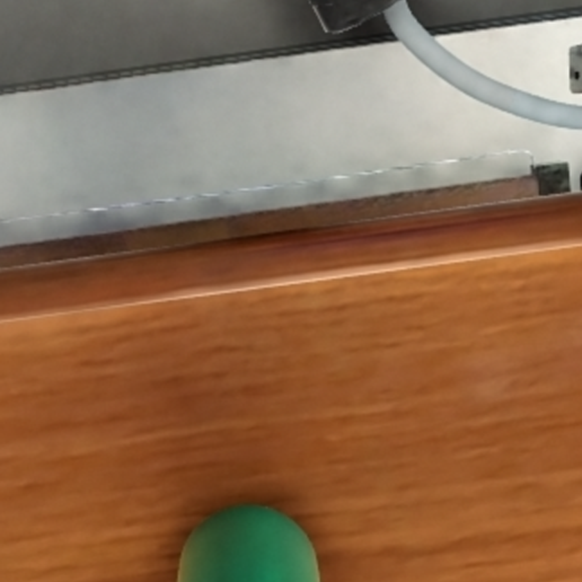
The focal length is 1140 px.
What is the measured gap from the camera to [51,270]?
0.790 feet

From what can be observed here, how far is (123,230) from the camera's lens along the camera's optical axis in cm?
93.3

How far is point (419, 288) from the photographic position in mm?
237

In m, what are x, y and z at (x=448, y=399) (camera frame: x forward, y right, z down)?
(0.241, 0.033, 0.023)

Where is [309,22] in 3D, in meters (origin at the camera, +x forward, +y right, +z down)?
(0.235, 0.004, -0.055)

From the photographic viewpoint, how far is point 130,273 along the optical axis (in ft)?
0.78

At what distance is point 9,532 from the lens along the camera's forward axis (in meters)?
0.24

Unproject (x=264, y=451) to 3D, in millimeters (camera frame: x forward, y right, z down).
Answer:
(241, -6, 34)

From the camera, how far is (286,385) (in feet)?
0.78

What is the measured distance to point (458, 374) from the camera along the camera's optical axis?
0.24 meters

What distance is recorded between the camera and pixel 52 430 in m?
0.24

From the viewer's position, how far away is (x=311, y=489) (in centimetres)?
24.2
